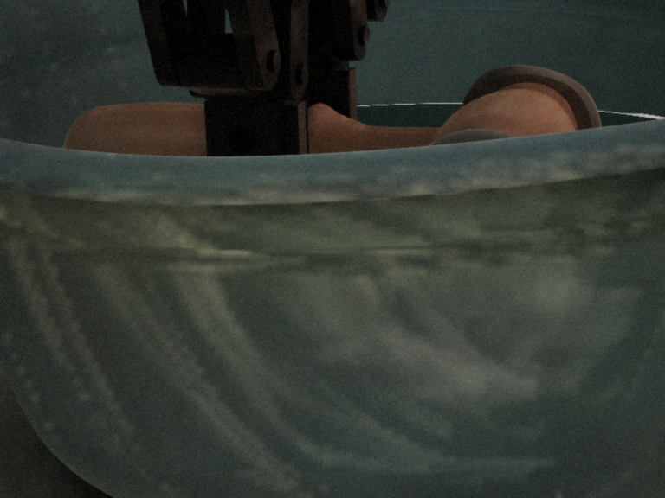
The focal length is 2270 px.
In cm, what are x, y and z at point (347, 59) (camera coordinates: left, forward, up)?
(-0.4, 53.8, 4.5)

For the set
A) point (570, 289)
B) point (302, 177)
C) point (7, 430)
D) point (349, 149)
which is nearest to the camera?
point (302, 177)

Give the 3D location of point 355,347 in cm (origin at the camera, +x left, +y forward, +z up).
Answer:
(-0.5, 45.2, -2.0)

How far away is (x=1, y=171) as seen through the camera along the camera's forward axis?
1.454ft

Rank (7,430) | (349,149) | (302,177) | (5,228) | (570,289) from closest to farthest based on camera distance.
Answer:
1. (302,177)
2. (570,289)
3. (5,228)
4. (349,149)
5. (7,430)

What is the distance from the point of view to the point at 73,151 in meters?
0.44

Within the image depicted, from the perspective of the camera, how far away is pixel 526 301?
449 mm

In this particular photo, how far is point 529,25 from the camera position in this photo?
640 millimetres

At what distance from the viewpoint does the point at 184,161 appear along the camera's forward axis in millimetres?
428

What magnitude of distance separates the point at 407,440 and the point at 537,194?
0.06 metres

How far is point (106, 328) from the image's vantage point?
471 mm

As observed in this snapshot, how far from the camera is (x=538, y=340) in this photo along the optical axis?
45.3 cm

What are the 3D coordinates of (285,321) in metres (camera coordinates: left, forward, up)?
(0.009, 0.451, -0.014)

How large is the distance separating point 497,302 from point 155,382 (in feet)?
0.24

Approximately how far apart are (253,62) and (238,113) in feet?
0.09

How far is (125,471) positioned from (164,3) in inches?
4.03

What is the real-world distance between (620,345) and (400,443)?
4.9 centimetres

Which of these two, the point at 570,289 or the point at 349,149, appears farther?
the point at 349,149

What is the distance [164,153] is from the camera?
521 millimetres

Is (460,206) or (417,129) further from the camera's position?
(417,129)

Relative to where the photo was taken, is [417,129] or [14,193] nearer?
[14,193]

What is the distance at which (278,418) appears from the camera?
18.21 inches

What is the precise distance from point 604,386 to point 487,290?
3.5cm
